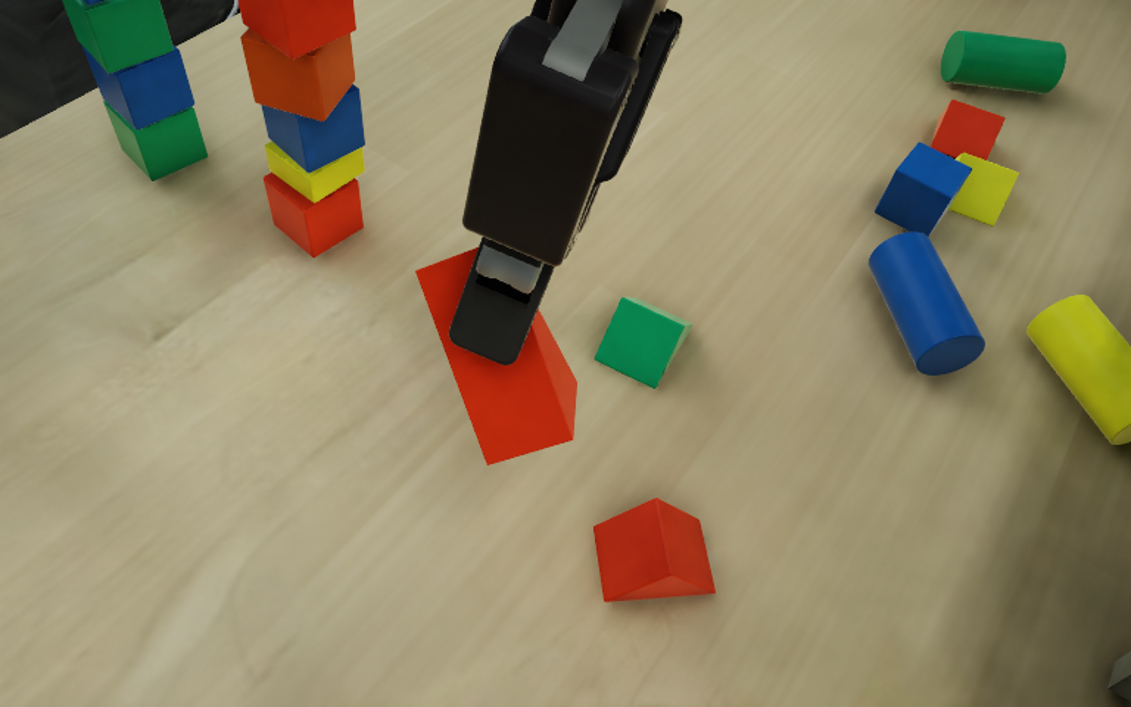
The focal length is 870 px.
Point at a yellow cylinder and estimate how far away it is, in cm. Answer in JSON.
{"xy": [1093, 348], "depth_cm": 36.8}
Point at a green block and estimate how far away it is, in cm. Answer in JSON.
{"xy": [1009, 64], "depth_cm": 50.2}
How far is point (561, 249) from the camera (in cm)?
21.2
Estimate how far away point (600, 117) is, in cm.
17.5
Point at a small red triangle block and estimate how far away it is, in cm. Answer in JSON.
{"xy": [635, 564], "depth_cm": 30.4}
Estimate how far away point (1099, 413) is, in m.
0.364
